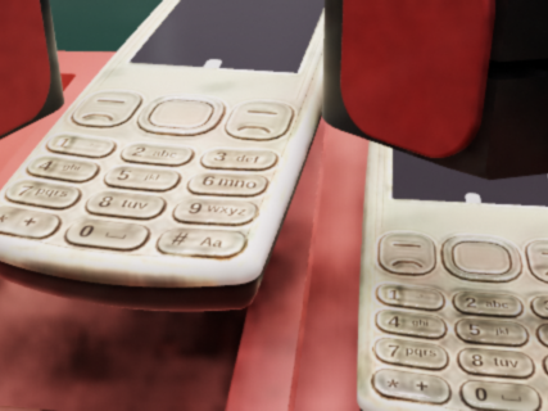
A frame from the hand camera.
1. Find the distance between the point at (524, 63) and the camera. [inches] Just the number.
4.6
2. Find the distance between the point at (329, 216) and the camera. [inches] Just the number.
7.9
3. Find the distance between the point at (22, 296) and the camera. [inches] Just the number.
7.0
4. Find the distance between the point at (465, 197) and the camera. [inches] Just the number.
7.1
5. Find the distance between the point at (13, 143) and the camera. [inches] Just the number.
9.5
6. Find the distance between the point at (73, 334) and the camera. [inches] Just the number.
6.5
